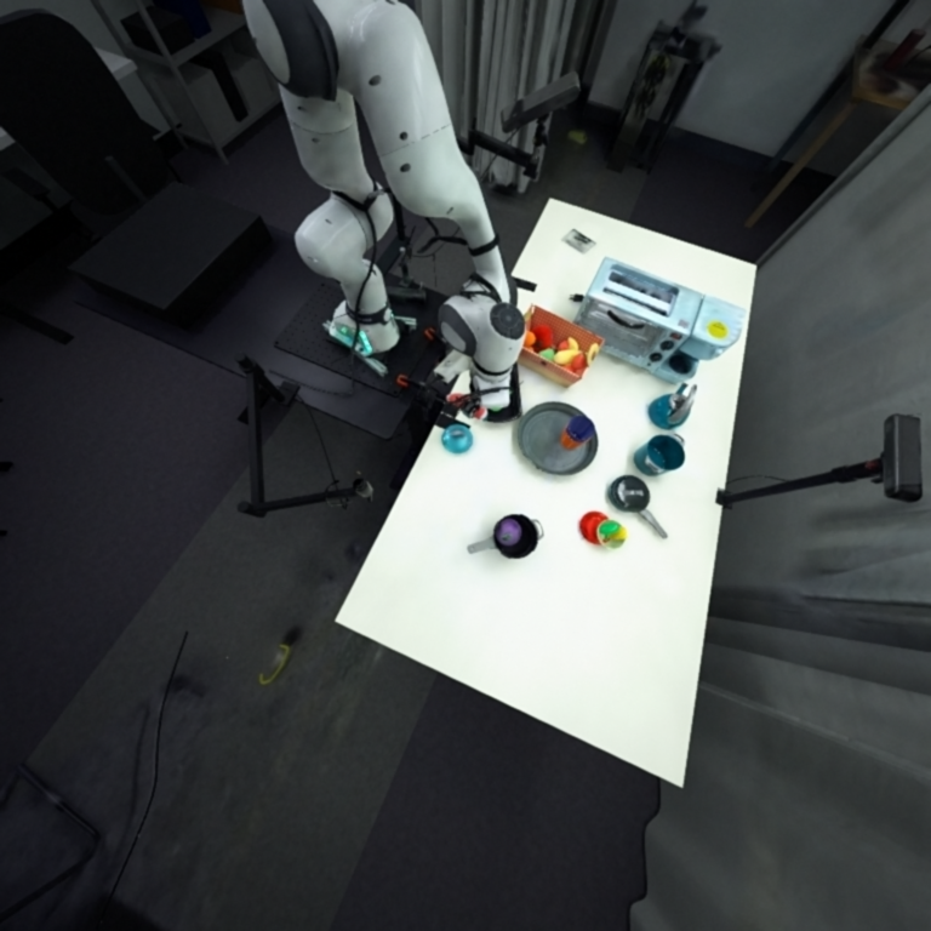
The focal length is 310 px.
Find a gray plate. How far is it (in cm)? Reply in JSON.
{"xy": [548, 428], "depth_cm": 99.2}
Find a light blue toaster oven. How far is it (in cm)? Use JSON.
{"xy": [720, 323], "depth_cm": 90.2}
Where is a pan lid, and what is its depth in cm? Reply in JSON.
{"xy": [634, 491], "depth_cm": 89.3}
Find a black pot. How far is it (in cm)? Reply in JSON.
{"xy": [529, 541], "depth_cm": 86.5}
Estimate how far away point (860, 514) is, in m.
1.008
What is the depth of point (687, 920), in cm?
102.3
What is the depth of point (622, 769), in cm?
134.7
